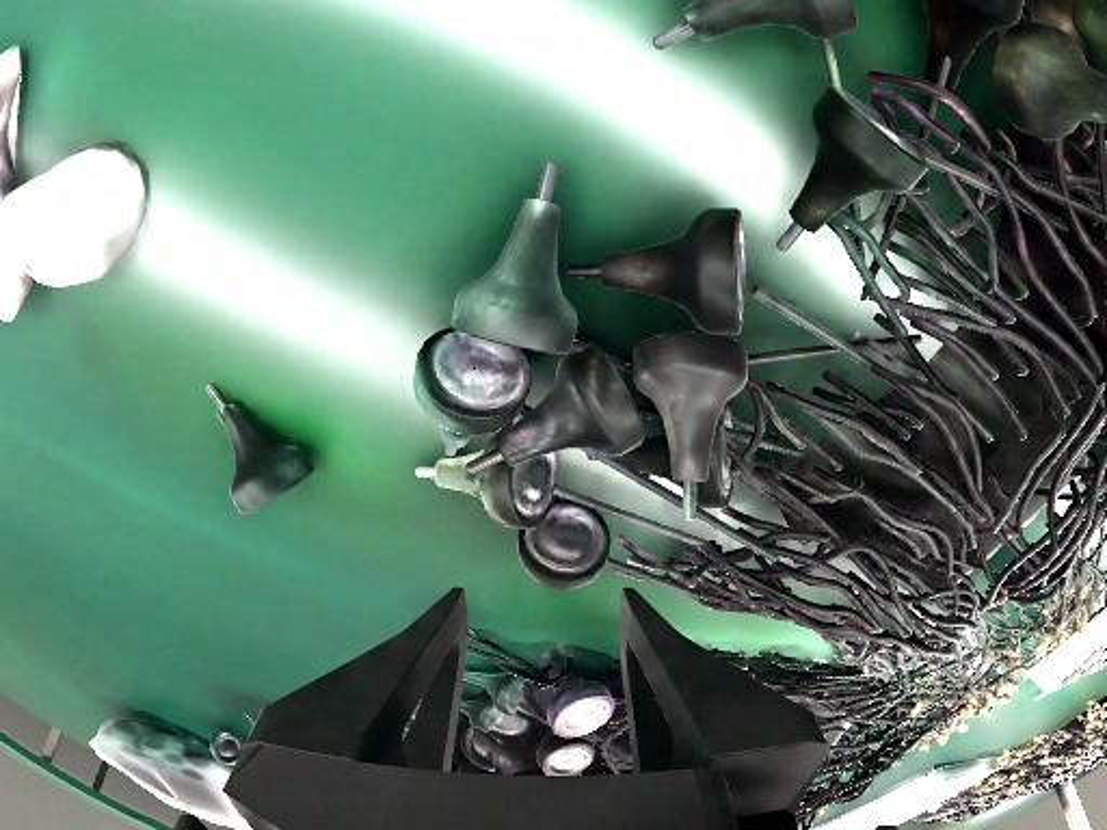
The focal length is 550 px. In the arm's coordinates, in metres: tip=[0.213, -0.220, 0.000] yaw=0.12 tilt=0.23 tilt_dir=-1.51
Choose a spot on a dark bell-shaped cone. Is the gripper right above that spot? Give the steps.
Dark bell-shaped cone: at (578, 532)
Where the gripper would land: (543, 585)
Gap right in the image ~ 0.009 m
Gap up in the image ~ 0.011 m
Image right, in the arm's axes = (cos(yaw), sin(yaw)) = (cos(0.12), sin(0.12)) = (0.993, 0.120)
Image up, in the arm's axes = (-sin(yaw), cos(yaw)) = (-0.120, 0.993)
Move = gap right * image right + gap up * image up = 0.009 * (0.993, 0.120) + 0.011 * (-0.120, 0.993) = (0.008, 0.012) m
Goal = tip + move = (0.213, -0.220) + (0.008, 0.012) = (0.221, -0.208) m
Length of the move = sqrt(0.008**2 + 0.012**2) = 0.014 m
Lined up (within 0.02 m)? 0.014 < 0.02, so yes
